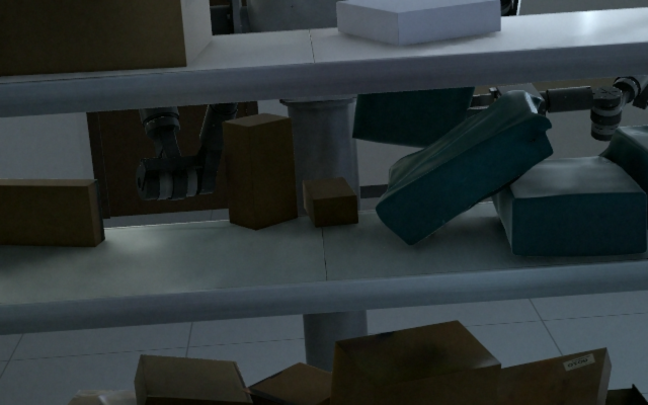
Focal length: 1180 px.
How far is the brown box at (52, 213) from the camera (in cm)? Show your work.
Physical size ≈ 12.4 cm
Edge pixels: (52, 179), (52, 245)
Size in the image = 245 - 179 = 66 px
Distance = focal length · physical size / size in the image = 1180 · 12.4 / 66 = 221.7 cm
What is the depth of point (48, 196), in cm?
217.7
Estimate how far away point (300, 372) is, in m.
2.262
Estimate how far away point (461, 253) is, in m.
2.024
